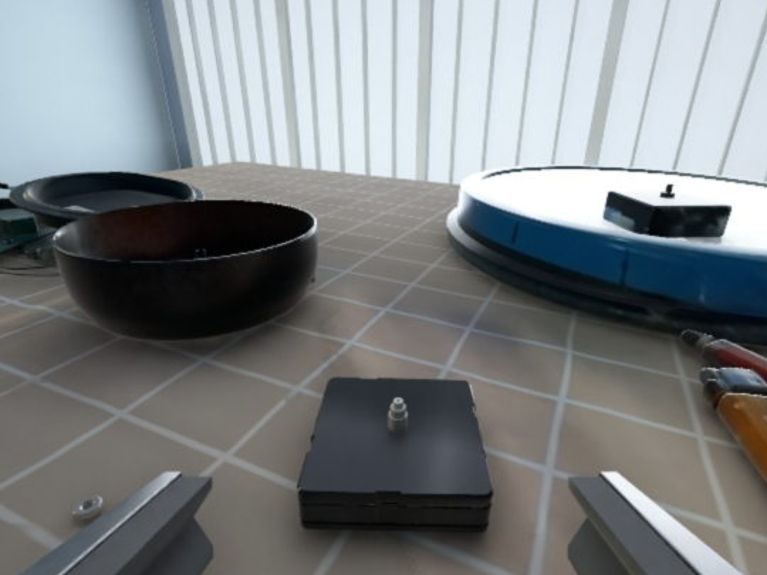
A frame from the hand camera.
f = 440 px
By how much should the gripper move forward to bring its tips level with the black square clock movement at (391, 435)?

Measured along the approach axis, the fingertips are short of the black square clock movement at (391, 435) by 24 mm.

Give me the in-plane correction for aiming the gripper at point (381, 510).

To line the gripper up with point (381, 510), it should move 4 mm to the left and 10 mm down.

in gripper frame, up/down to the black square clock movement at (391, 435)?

Seen from the wrist camera, the black square clock movement at (391, 435) sits off the gripper axis vertically, at 4 mm up.

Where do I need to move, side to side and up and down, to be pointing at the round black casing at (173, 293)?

Aiming the tool tip at the round black casing at (173, 293) without moving forward requires 102 mm to the left and 49 mm up.

